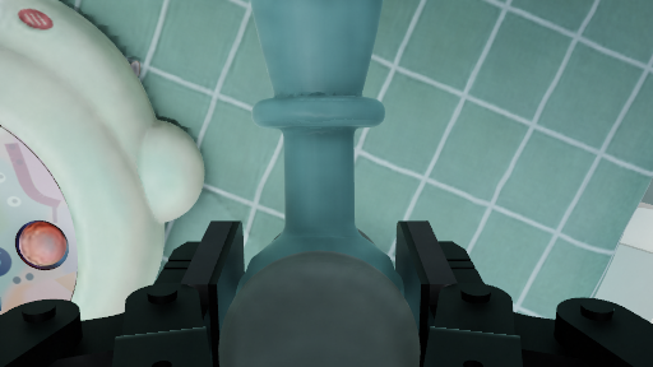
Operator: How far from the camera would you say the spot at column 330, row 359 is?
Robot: It's about 0.114m away.
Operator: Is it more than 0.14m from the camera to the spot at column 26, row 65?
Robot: Yes.
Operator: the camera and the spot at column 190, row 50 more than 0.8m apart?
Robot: No.
